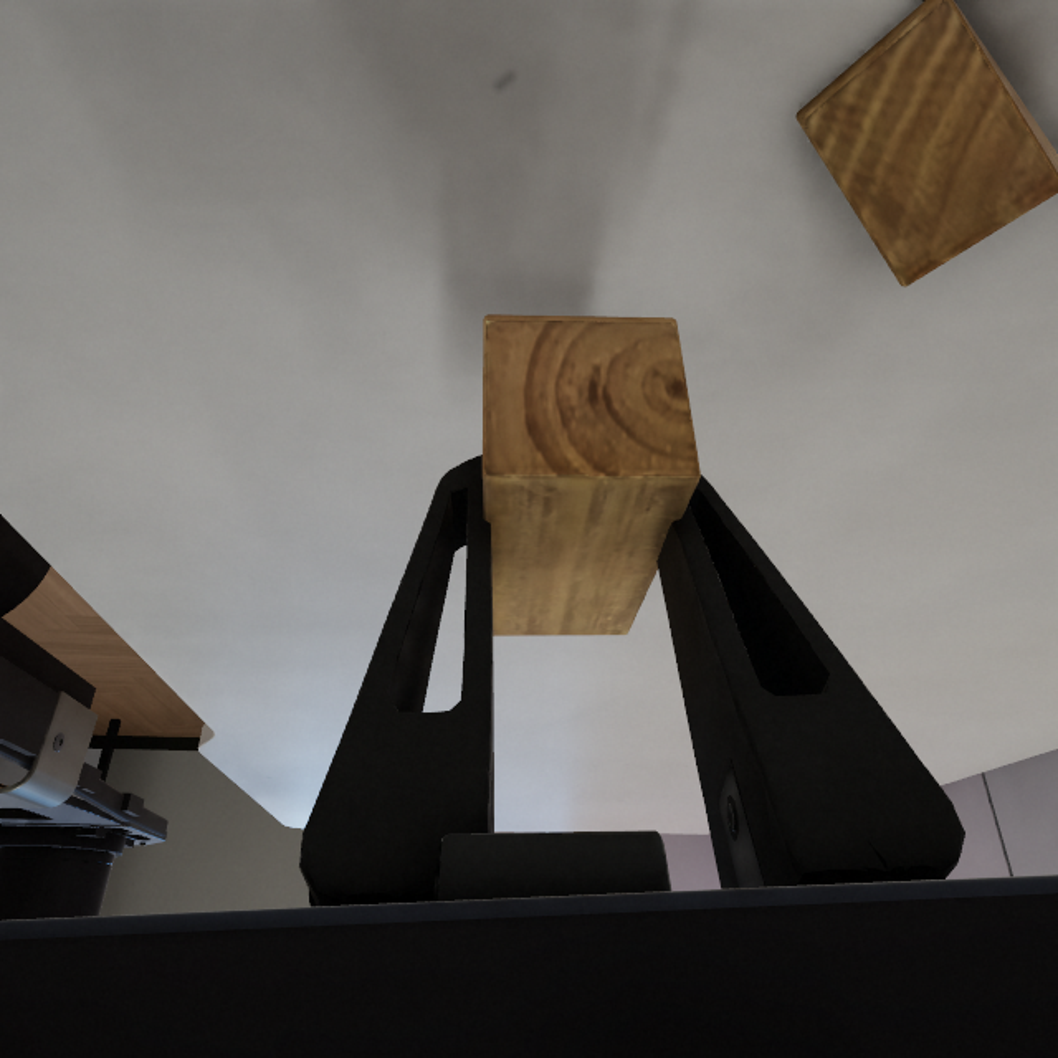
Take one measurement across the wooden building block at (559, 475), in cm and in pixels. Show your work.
Actual span ≈ 2.9 cm
Endpoints: (482, 475), (700, 475)
Span in the image = 700 - 482 = 218 px
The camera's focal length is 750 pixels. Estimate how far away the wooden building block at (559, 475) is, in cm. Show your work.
Depth = focal length × actual span / span in the image = 750 × 2.9 / 218 = 10.0 cm
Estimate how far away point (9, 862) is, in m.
0.542
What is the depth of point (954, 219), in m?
0.116
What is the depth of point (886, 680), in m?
0.386
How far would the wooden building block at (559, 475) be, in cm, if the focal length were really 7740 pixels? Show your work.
Depth = focal length × actual span / span in the image = 7740 × 2.9 / 218 = 103.0 cm
